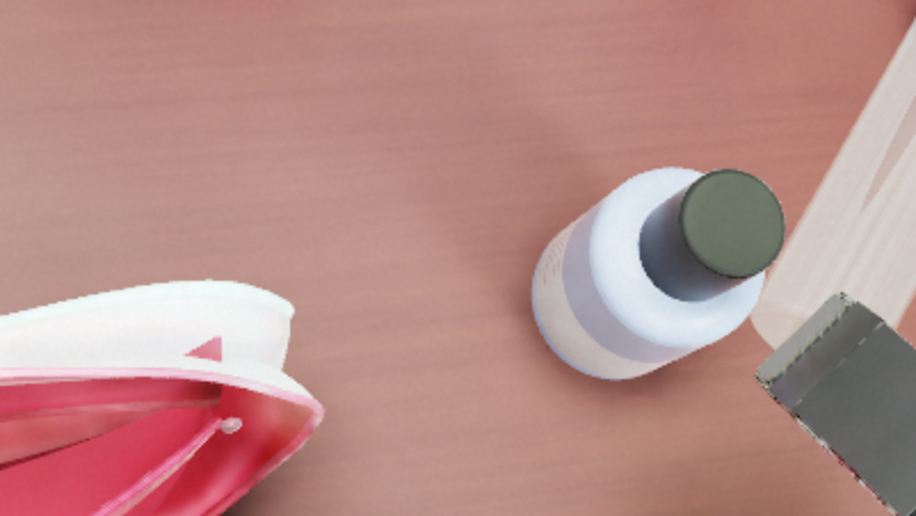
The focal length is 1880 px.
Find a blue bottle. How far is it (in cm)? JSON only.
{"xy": [599, 316], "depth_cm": 46.9}
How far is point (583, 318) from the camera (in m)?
0.479
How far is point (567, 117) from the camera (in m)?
0.534
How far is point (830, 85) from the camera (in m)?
0.555
